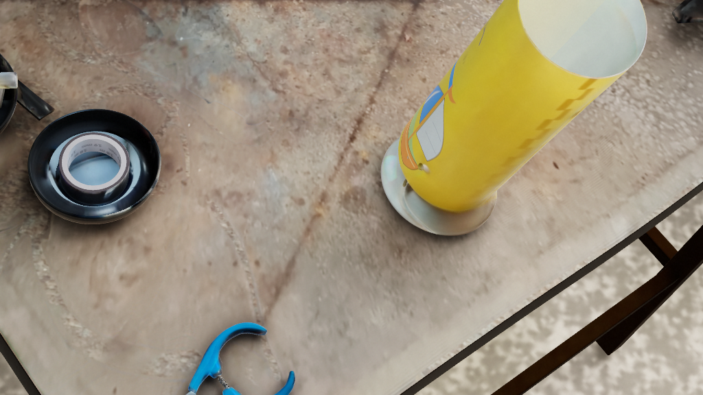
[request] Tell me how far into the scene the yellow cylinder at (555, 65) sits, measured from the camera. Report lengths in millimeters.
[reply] About 742 millimetres
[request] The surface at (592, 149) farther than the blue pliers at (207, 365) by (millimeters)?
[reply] About 181 millimetres
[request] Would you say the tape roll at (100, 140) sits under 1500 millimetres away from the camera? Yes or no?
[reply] Yes
